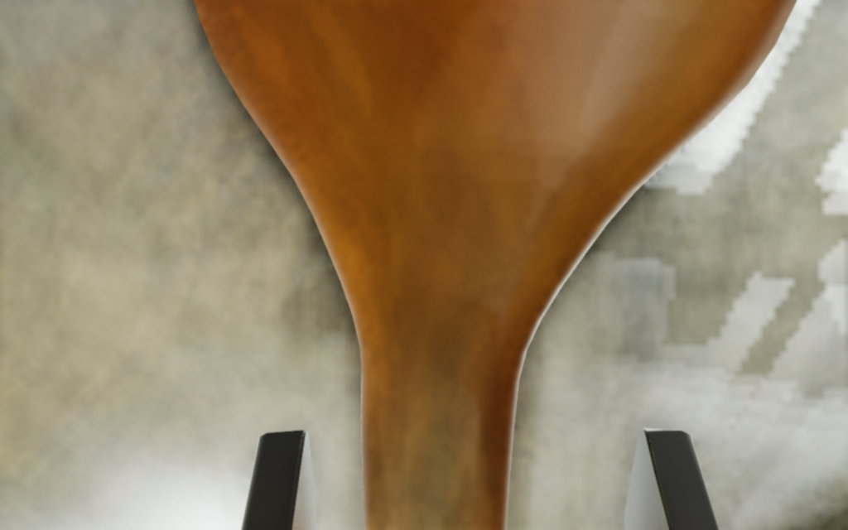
Along the approach direction, how far is pixel (662, 319) past the fingertips (cm)? Answer: About 1.2 cm.
Would a move to the left bring the gripper in line with pixel (826, 317)? Answer yes or no. Answer: no
can u tell if pixel (762, 409) is left or right of gripper Answer: Right.
Left/right offset of pixel (662, 319) with respect to the end effector (cm)? Answer: Something like 2.9 cm to the right.
What forward distance along the gripper's axis separates the fingertips from pixel (826, 317) (cm)? Answer: Roughly 1.2 cm ahead of the tips.
